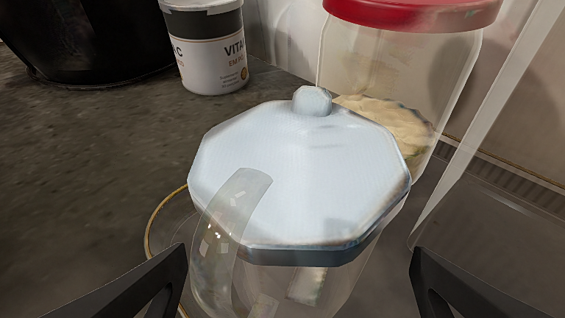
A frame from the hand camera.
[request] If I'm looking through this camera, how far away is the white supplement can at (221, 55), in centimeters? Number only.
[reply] 32.9
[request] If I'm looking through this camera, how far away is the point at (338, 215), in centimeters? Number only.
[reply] 8.8
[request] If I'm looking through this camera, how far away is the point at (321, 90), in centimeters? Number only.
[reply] 12.8
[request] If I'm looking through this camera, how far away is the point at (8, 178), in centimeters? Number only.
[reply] 25.4
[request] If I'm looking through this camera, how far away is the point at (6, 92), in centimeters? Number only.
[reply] 37.2
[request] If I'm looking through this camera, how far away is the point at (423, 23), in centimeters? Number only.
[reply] 13.6
